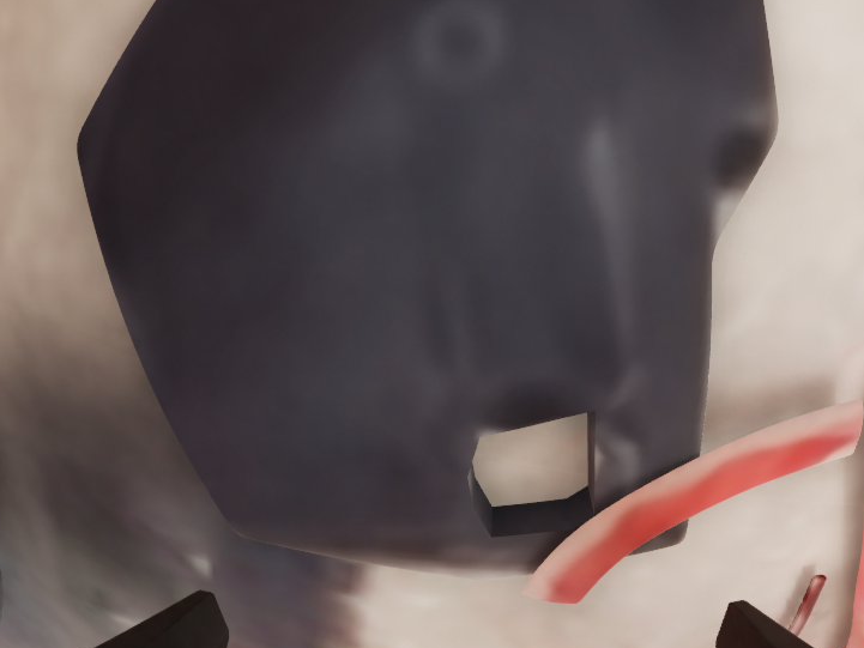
how far till the fingertips are even with pixel column 668, row 526
(Unit: centimeters) A rough figure will do. -> roughly 1 centimeter
Does the end effector have to travel left to line up with the panel at column 375, row 238? Reply YES or NO. -> YES
how far r the fingers from pixel column 303, row 438
(Unit: centimeters) A rough figure will do. -> roughly 5 centimeters
Across and up/down, how far is pixel column 668, row 526 from where the TCP is pointing? (Unit: centimeters) A rough figure will do. -> right: 4 centimeters, then up: 2 centimeters
In the camera on the hand, the panel at column 375, row 238 is how much up or down from the gripper center line? (Unit: centimeters) A rough figure will do. -> up: 7 centimeters
